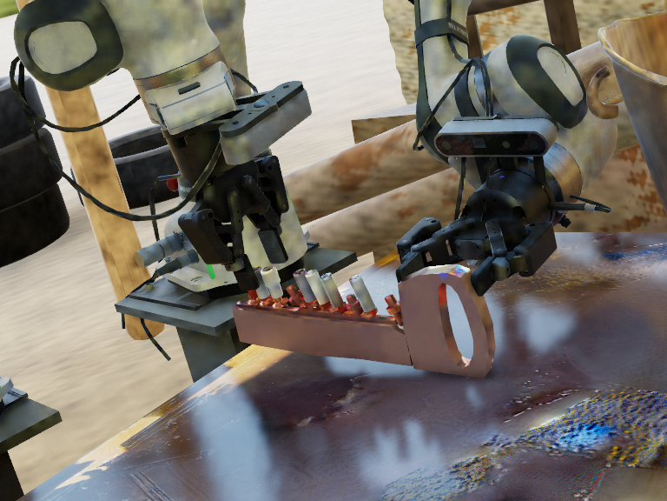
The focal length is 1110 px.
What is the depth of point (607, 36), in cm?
87.8
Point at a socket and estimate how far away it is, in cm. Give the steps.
Pixel: (301, 278)
Endpoints: (298, 269), (310, 301)
Size in the image = sqrt((310 - 298)^2 + (301 - 269)^2) = 34 px
Real size ≈ 3.3 cm
Depth = focal length * real size / size in the image = 1110 * 3.3 / 34 = 107.7 cm
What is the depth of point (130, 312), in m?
1.455
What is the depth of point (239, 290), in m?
1.372
